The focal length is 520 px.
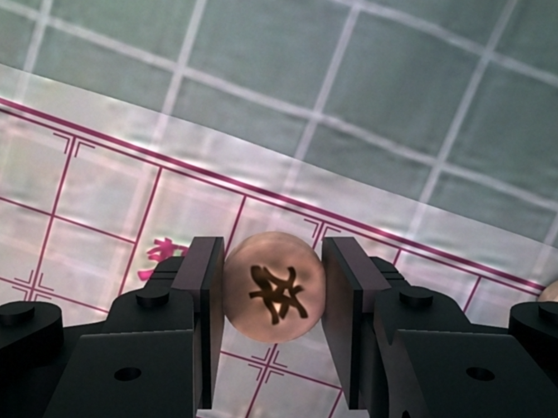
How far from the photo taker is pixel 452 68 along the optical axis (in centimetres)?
17.8

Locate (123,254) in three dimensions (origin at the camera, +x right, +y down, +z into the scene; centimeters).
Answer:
(-5.6, 1.6, 18.5)

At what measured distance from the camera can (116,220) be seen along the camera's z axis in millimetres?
182

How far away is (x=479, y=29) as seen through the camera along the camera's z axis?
175 millimetres

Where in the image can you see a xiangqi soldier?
(258,285)

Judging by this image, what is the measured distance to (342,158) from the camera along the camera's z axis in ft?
0.598

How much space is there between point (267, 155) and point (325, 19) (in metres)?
0.049

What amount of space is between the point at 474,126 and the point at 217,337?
124 mm

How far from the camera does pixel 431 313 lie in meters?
0.075

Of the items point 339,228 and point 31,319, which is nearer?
point 31,319

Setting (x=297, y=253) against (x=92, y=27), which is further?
(x=92, y=27)

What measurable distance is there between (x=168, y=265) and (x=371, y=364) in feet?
0.159

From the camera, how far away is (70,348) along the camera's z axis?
0.240 ft

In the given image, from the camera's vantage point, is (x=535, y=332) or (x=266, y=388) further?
(x=266, y=388)

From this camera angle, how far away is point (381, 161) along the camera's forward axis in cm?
18.3

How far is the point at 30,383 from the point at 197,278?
32 mm

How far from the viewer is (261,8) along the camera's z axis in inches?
6.71

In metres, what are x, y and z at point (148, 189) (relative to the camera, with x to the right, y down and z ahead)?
(-0.046, -0.007, 0.180)
